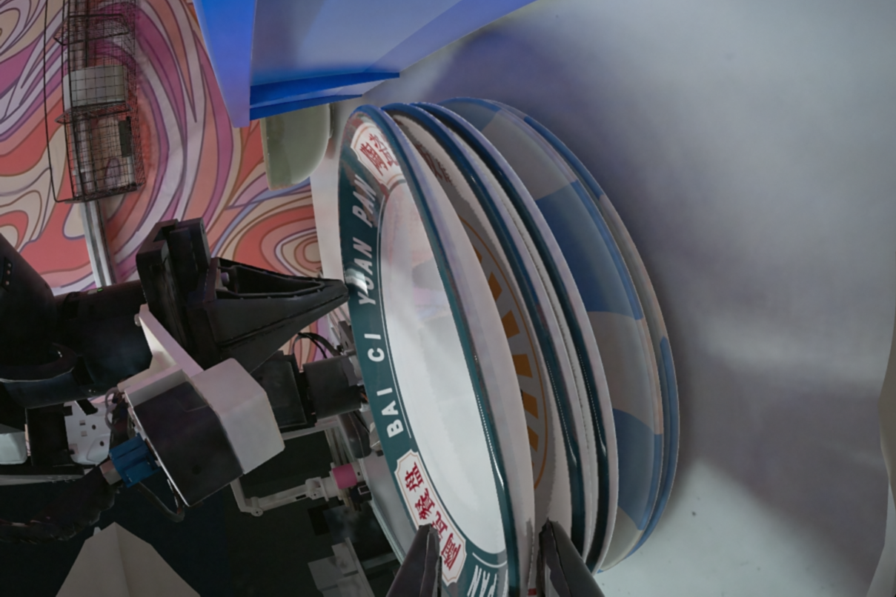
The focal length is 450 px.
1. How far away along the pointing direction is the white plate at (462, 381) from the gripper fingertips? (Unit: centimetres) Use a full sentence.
Only counting the approach direction, the white plate at (462, 381) is forward of the fingertip plane by 5.6 cm.
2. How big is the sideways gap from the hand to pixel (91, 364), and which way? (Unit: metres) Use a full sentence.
Measured sideways from the fingers, the position of pixel (91, 364) is 0.187 m to the left.
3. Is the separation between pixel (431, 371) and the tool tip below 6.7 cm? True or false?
false
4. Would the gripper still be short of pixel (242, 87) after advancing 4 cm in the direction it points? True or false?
true
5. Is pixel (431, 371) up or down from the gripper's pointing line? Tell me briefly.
Shift down.
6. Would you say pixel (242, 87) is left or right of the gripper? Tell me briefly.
To reach pixel (242, 87), the hand has to go left.
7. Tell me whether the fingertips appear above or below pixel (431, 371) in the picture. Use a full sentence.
The fingertips appear below pixel (431, 371) in the picture.
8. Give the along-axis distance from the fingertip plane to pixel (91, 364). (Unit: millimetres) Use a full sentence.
Ignoring sideways offset, pixel (91, 364) is ahead of the fingertips along the approach axis by 62 mm.
